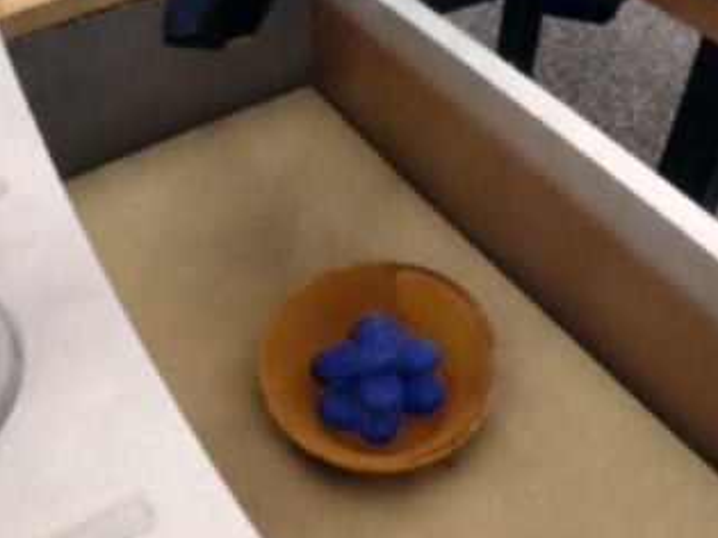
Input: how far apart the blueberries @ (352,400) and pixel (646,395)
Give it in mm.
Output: 106
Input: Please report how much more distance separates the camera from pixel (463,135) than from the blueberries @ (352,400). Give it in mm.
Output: 40
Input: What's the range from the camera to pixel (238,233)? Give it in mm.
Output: 314
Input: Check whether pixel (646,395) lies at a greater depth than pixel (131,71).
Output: No.
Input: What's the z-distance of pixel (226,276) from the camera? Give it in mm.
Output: 299
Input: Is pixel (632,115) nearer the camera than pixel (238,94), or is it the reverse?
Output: pixel (238,94)
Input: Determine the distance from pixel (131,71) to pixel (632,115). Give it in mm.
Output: 963
